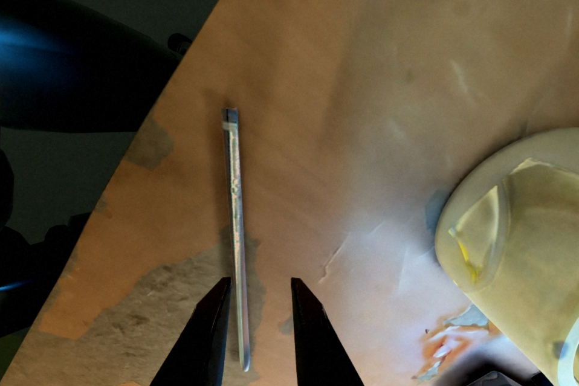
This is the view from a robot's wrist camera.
* **the point at (9, 72) lateral offset from jaws:** left by 15 cm
* **the thin metal rod at (229, 157) forward distance from tips along the approach axis:** 4 cm
* **the point at (16, 5) sideways correction:** left by 14 cm
* **fingertips to the point at (16, 5) along approach axis:** 11 cm
* **the thin metal rod at (229, 157) left-right relation to gripper:** left
